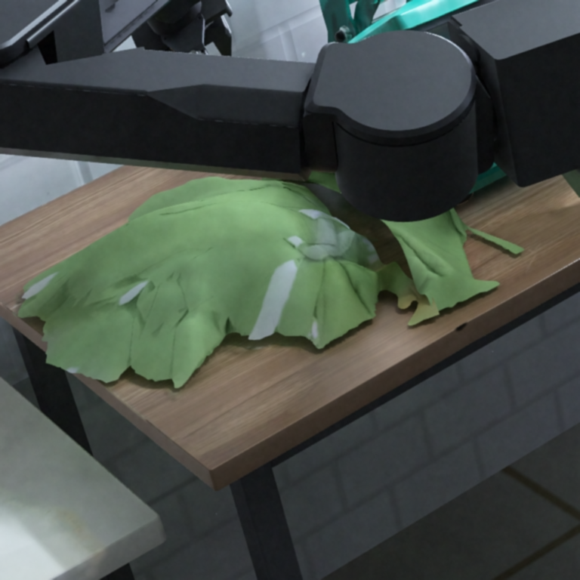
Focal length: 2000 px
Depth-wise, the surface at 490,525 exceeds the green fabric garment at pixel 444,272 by 0.91 metres.
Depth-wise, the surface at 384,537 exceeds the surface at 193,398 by 0.98 metres.
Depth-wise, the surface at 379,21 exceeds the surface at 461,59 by 0.48 metres.
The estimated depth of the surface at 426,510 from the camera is 2.92 metres.
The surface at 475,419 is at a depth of 2.91 metres.
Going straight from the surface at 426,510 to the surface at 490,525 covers 0.10 metres.
